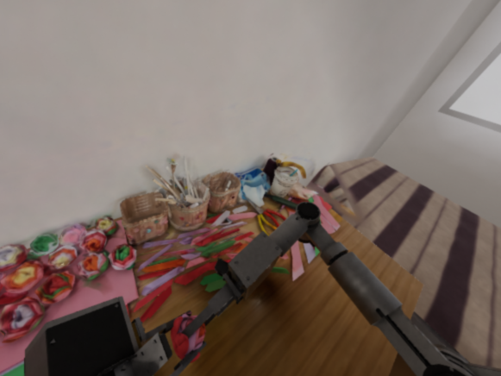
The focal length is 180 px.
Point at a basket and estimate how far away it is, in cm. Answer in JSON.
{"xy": [153, 216], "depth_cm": 44.1}
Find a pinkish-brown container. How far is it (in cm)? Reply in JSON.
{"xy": [222, 203], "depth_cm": 57.9}
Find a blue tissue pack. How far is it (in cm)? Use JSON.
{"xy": [247, 179], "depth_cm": 69.4}
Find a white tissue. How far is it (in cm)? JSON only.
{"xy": [256, 194], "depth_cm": 66.3}
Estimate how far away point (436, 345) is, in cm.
30.0
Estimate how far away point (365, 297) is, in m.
0.293
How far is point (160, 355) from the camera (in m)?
0.192
